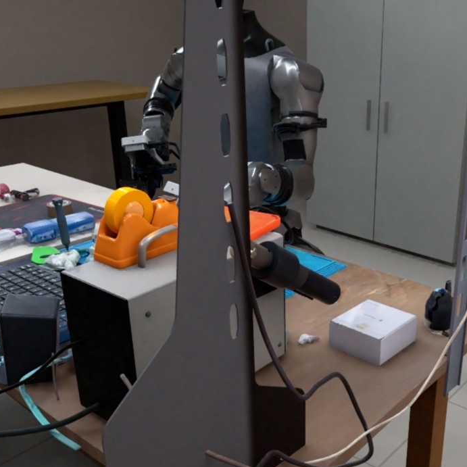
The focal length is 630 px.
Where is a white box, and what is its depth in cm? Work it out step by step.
Location: (363, 329)
Opposite edges: (334, 318), (408, 344)
Size in pixels = √((408 - 334)² + (344 - 318)²) = 78 px
Physical size ≈ 10.6 cm
Distance = focal length · physical size / size in pixels = 630 · 10.6 / 78 = 85.6 cm
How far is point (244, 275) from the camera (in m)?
0.517
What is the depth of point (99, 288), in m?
0.613
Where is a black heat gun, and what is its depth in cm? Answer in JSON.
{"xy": [269, 257], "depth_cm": 67.5}
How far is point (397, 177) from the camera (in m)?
3.001
